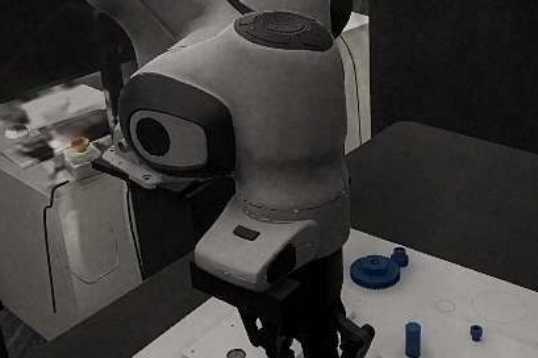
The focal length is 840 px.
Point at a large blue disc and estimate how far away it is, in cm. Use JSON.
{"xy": [383, 270], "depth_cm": 104.4}
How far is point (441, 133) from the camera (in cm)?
141.9
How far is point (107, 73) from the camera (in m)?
1.887
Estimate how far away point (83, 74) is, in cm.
208.4
